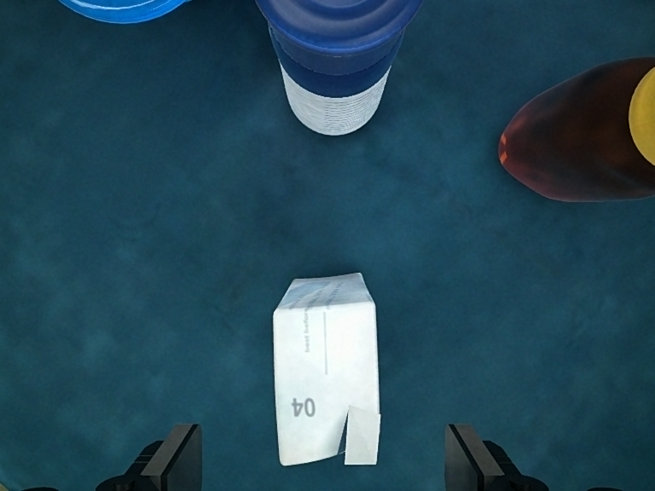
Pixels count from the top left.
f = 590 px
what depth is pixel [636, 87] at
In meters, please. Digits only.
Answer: 0.202
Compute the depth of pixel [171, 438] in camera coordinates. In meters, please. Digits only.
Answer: 0.163
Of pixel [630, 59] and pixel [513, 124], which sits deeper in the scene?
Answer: pixel [513, 124]
